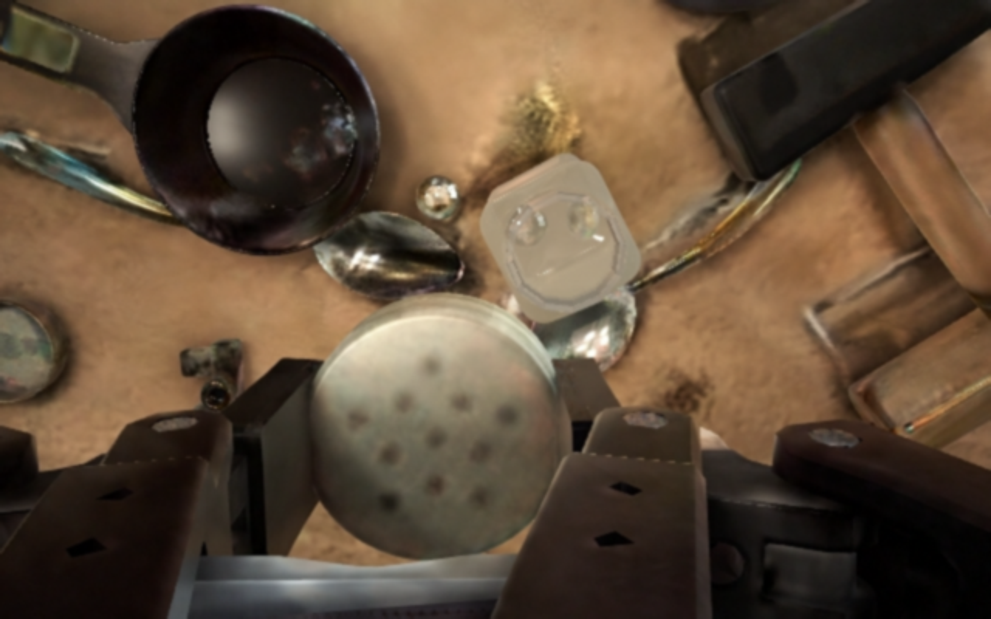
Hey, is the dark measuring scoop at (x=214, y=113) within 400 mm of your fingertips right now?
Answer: yes
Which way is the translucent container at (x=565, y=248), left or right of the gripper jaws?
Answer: right
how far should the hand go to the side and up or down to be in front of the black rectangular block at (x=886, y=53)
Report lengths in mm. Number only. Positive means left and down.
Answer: -149, -80
